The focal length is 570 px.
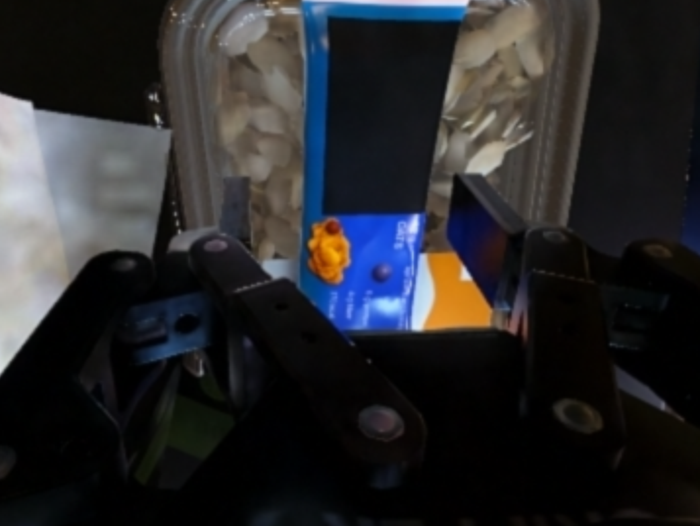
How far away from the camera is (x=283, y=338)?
3.50 inches

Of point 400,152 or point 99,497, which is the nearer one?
point 99,497

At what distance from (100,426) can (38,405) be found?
0.011m

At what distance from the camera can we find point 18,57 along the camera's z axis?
22.3 cm

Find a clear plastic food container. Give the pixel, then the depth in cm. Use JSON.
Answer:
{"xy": [151, 95], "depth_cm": 17.9}

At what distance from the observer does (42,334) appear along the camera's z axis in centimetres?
9.1

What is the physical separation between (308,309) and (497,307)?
0.066m

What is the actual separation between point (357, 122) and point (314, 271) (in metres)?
0.058

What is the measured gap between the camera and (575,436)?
0.256 ft

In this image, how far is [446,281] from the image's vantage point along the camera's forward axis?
23.1cm

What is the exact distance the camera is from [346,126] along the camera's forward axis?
179 mm

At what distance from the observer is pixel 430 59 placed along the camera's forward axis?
0.175 m

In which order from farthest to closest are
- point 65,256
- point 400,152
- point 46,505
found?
point 65,256
point 400,152
point 46,505

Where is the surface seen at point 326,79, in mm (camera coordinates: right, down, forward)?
(-8, -57, 171)

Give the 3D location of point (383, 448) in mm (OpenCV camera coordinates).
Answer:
(3, 22, 74)

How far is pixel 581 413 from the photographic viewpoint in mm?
81

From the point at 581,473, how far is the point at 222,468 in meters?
0.045

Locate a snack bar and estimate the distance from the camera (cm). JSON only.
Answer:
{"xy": [369, 173], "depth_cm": 18.9}
